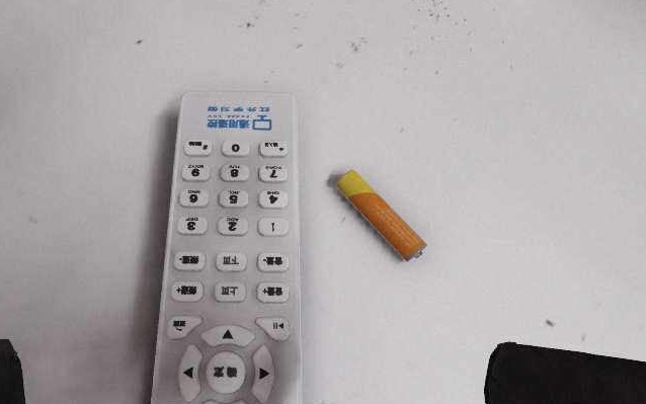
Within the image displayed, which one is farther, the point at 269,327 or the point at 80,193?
the point at 80,193

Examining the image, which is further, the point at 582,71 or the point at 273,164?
the point at 582,71

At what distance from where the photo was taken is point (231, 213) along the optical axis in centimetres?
13.4

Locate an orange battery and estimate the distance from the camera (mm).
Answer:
(411, 246), 151 mm

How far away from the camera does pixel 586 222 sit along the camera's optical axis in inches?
7.09

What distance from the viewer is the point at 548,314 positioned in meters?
0.158

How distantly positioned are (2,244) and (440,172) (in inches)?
7.39

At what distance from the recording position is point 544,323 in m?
0.156

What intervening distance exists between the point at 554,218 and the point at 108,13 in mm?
234

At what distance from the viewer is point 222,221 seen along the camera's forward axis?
0.428ft

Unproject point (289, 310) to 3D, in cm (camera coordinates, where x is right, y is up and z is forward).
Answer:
(-1.2, -3.7, 12.3)

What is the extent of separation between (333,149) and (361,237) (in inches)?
1.71

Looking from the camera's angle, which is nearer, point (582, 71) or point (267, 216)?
point (267, 216)

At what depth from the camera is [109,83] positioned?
17.6cm

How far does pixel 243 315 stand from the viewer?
0.394 feet

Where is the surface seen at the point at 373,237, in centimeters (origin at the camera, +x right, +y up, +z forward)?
(1.9, -1.6, 16.1)

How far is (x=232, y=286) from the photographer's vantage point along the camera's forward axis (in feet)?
0.399
